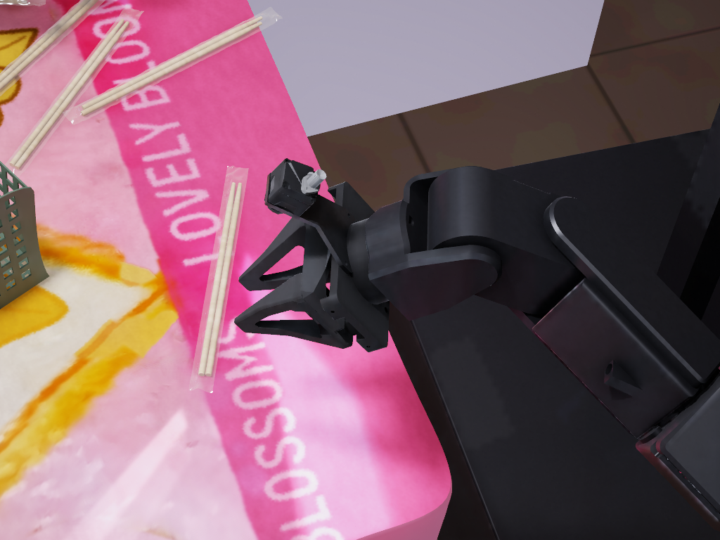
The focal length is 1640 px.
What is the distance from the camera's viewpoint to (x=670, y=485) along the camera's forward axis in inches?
67.20

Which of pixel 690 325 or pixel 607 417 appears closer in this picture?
pixel 690 325

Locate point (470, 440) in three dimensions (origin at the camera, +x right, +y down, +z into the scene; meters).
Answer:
(0.116, 0.179, 1.721)

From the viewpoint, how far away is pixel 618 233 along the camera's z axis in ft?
6.249

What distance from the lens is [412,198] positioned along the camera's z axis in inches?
42.36

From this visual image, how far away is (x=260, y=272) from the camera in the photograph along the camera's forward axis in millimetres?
1143

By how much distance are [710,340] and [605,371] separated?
0.071 metres

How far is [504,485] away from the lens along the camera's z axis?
5.551 ft

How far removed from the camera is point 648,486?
1704mm

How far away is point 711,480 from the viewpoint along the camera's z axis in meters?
1.010

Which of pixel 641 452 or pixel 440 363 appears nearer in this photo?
pixel 641 452

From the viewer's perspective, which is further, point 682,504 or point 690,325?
point 682,504

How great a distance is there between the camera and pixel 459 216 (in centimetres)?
103.9

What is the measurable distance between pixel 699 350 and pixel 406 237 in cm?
20.1

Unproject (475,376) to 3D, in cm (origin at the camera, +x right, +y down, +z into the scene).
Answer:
(12.5, 11.5, 177.0)

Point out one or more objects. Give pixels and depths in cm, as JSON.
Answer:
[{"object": "dark green utensil basket", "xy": [25, 209], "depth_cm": 125.1}]

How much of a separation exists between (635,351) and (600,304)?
3.8 cm

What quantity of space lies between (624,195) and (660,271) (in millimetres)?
181
